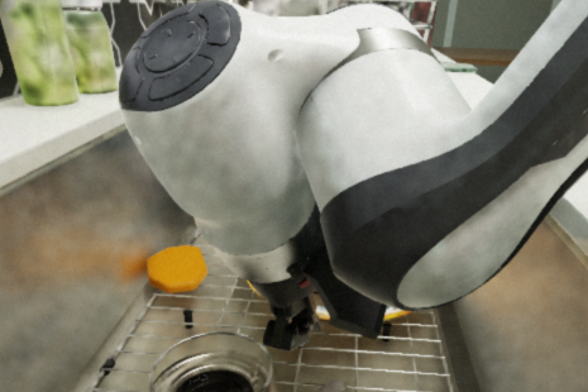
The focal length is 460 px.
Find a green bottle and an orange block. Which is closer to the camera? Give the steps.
Green bottle: at (56, 86), depth ≈ 51.8 cm
Orange block: at (177, 273), depth ≈ 59.9 cm
Depths: 51.8 < 59.9
Closer: green bottle
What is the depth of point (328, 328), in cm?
57.9
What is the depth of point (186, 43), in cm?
21.3
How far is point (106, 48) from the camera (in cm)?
58.7
